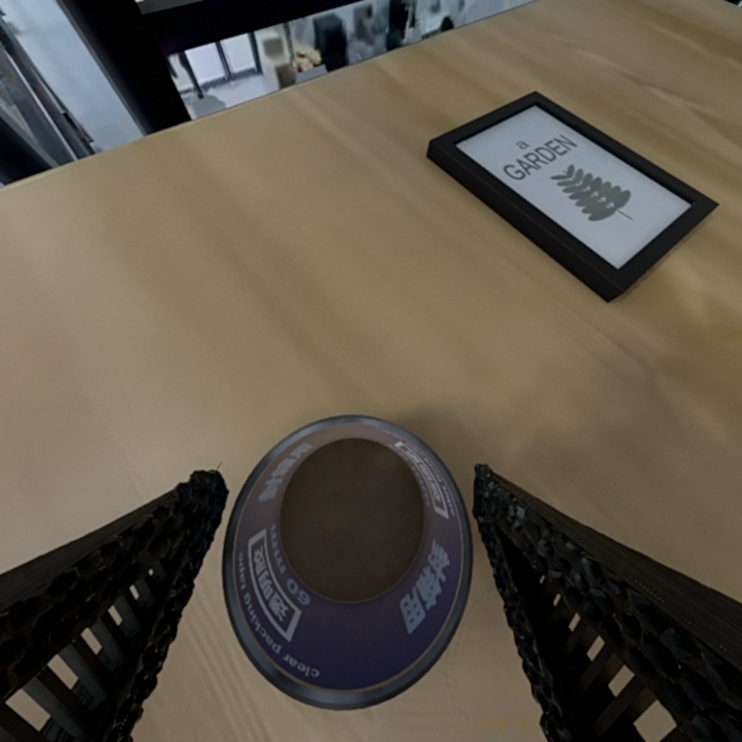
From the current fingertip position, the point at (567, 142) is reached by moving 20.4 cm right, 18.0 cm up and 23.2 cm forward.
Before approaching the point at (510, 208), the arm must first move 12.7 cm right and 11.5 cm up.
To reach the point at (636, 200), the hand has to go right.
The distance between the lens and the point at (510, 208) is 20.8 cm.
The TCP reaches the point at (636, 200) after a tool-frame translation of 24.2 cm right, 12.4 cm up and 18.0 cm forward.
